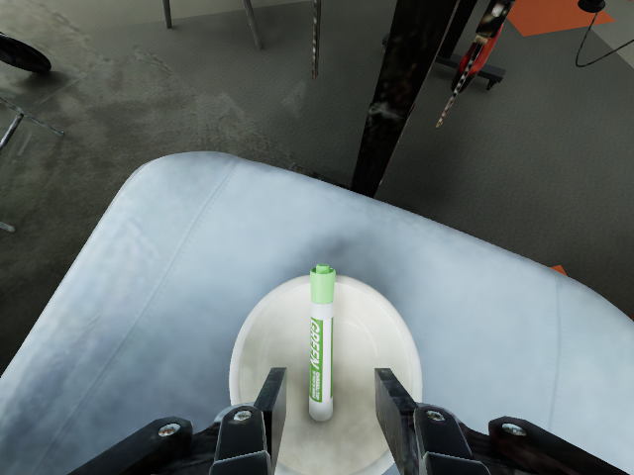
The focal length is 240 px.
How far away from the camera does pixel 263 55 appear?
1.303 meters

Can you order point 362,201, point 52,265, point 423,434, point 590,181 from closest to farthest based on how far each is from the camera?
1. point 423,434
2. point 362,201
3. point 52,265
4. point 590,181

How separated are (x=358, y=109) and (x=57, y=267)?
53.85 inches

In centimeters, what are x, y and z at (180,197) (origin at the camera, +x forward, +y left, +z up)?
(24.7, 13.9, 4.1)

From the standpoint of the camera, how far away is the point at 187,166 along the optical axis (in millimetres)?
257

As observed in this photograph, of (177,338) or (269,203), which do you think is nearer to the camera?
(177,338)

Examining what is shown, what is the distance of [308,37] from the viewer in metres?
1.364

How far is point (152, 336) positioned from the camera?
22.0 cm

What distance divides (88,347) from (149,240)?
0.098 metres

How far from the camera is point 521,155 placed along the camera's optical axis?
106.3 centimetres

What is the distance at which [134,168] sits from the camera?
1.031 meters

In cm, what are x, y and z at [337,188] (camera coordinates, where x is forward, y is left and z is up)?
(30.4, -2.5, 6.1)

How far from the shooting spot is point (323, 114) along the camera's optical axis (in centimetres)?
114.9

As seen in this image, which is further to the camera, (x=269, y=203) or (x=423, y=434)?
(x=269, y=203)

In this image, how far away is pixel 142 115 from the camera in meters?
1.143

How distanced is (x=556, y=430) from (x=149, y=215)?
380 mm

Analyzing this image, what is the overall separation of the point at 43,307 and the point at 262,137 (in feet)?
3.297
